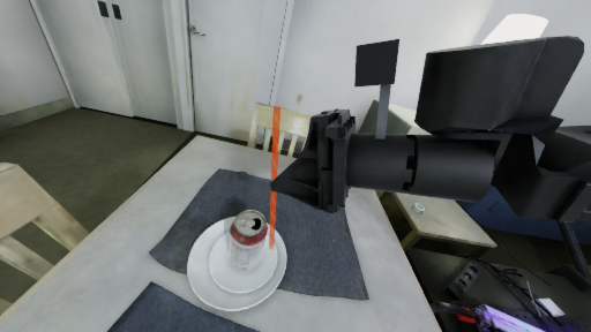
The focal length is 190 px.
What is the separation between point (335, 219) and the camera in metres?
0.569

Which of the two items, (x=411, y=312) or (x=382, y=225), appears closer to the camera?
(x=411, y=312)

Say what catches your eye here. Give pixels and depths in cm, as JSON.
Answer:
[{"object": "red straw", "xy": [276, 151], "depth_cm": 22.9}, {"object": "drink can", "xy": [252, 246], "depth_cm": 31.9}, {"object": "dark grey bar", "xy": [465, 284], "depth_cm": 51.0}, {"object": "large white plate", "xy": [200, 286], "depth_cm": 33.2}]

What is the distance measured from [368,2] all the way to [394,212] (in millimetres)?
1825

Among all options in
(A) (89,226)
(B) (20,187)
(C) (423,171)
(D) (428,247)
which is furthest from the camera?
(D) (428,247)

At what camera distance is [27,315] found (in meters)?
0.269

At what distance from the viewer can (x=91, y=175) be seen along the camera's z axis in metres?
1.343

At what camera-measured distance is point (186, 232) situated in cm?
42.2

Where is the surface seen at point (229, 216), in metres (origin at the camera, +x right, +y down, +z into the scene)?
(-0.173, 0.131, 0.484)

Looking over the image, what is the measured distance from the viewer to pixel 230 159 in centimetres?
68.0

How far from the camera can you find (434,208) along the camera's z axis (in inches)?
55.78

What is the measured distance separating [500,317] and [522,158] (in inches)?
20.94

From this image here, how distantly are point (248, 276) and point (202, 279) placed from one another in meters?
0.084

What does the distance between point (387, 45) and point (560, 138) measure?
0.146 meters

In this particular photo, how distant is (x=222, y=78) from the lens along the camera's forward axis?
1840mm

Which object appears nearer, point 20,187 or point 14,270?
point 20,187

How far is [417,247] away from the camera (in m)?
1.260

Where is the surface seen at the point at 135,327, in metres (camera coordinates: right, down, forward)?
(-0.244, 0.248, 0.284)
